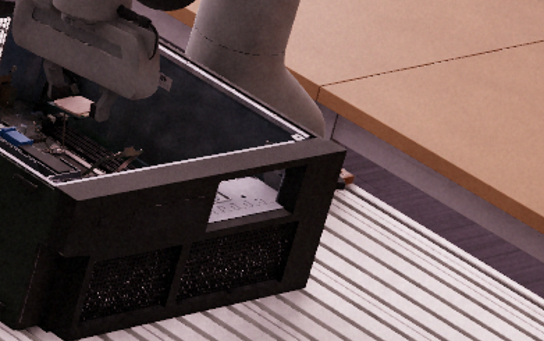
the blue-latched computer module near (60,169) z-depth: 4.02 metres
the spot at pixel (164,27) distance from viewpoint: 5.31 metres
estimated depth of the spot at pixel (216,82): 4.33 metres
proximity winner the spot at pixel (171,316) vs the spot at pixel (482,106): the spot at pixel (171,316)
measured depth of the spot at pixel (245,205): 4.22 metres
